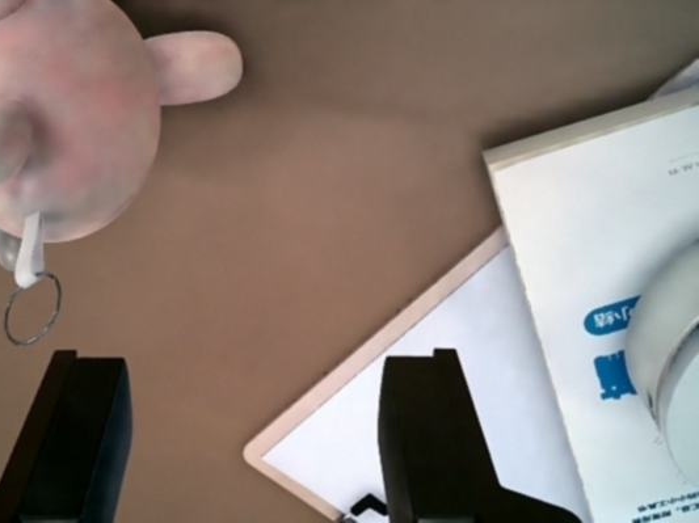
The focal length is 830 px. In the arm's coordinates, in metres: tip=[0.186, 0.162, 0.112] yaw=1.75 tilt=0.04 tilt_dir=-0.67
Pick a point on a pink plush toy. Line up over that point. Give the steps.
Pink plush toy: pixel (13, 126)
Going straight down, the gripper lands at: (277, 113)
Error right in the image ≈ -0.069 m
Error up in the image ≈ 0.032 m
Image right, in the arm's axes = (cos(yaw), sin(yaw)) = (cos(1.75), sin(1.75)) = (-0.178, 0.984)
Image up, in the arm's axes = (-sin(yaw), cos(yaw)) = (-0.984, -0.178)
Move = error right × image right + error up × image up = -0.069 × (-0.178, 0.984) + 0.032 × (-0.984, -0.178) = (-0.019, -0.074) m
New position = tip + move = (0.186, 0.162) + (-0.019, -0.074) = (0.167, 0.088) m
Length of the move = √((-0.019)² + (-0.074)²) = 0.076 m
Lined up before the move (within 0.02 m)? 0.076 ≥ 0.02, so no
